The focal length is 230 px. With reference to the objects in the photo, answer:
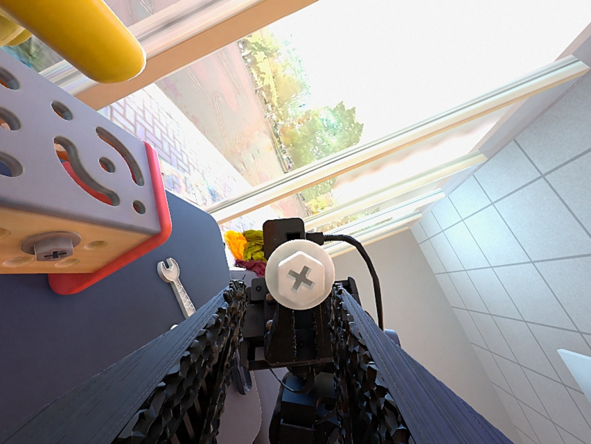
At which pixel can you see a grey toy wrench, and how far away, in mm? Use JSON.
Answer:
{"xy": [173, 272], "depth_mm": 472}

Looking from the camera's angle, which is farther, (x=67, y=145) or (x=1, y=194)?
(x=67, y=145)

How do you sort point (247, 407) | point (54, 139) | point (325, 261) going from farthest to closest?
point (247, 407) > point (54, 139) > point (325, 261)

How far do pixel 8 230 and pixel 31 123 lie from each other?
0.078m

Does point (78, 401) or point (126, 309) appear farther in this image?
point (126, 309)

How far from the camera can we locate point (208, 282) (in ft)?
1.958

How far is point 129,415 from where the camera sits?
0.036 meters

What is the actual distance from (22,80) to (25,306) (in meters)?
0.225

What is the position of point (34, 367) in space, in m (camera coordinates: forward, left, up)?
(0.234, 0.265, -0.148)

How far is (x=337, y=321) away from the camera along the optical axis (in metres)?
0.083

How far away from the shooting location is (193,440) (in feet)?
0.207

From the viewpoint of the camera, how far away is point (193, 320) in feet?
0.205

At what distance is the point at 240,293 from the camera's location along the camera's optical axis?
0.284 ft

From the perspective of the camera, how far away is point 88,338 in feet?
0.948

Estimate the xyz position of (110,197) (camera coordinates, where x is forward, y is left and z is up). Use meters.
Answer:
(0.218, 0.175, 0.023)

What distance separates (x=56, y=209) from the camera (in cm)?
16.3

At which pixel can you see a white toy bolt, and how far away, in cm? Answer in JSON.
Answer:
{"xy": [296, 260], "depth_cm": 10.2}

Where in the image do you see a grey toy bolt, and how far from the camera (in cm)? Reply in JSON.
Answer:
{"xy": [41, 245], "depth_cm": 17.6}

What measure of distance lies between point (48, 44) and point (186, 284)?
1.686 ft

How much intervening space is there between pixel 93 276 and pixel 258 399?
0.551m
